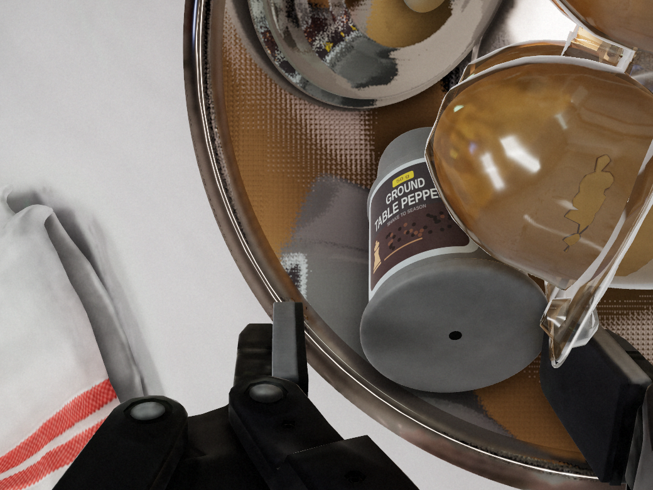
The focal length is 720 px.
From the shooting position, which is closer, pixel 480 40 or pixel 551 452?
pixel 551 452

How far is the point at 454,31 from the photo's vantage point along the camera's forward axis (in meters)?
0.21

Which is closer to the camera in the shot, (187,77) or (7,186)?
(187,77)

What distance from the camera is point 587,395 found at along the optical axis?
0.14 m

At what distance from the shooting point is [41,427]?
34.0cm

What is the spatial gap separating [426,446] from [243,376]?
0.07 m

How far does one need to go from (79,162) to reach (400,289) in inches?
8.64

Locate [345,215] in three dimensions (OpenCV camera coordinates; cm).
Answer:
(0.6, -0.9, 21.8)

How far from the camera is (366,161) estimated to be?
0.750 feet

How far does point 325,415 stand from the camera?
0.29 metres

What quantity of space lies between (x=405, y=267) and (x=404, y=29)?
3.02 inches

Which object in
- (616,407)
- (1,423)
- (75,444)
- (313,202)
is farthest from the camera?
(1,423)

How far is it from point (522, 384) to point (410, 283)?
55mm

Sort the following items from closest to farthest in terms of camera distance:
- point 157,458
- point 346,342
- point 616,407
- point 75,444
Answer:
point 157,458 → point 616,407 → point 346,342 → point 75,444

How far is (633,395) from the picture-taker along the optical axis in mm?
130

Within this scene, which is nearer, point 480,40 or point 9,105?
point 480,40

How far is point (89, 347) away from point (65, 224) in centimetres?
6.2

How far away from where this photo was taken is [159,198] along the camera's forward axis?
1.015 feet

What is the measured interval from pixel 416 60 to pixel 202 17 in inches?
2.54

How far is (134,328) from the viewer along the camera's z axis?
0.33m

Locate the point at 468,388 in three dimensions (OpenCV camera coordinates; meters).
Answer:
(0.036, 0.036, 0.182)

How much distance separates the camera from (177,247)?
12.18 inches

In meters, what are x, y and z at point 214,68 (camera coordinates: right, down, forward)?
(-0.030, -0.047, 0.193)
